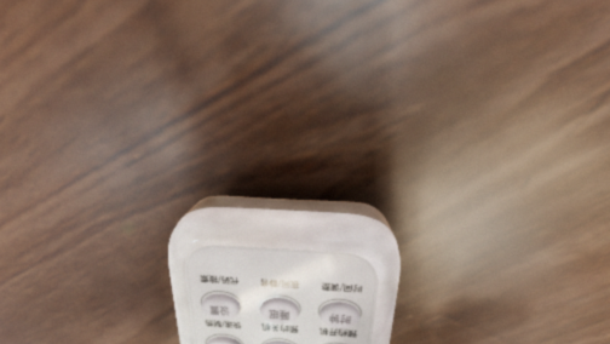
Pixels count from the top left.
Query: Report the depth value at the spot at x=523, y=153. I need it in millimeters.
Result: 76 millimeters
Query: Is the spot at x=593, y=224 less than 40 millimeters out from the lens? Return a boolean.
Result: false
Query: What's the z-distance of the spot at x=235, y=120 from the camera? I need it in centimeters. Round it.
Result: 8 centimeters
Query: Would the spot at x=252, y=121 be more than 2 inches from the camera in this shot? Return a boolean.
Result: true
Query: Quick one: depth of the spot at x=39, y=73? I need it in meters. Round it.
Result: 0.08 meters
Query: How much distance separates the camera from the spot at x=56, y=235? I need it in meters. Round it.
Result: 0.09 meters
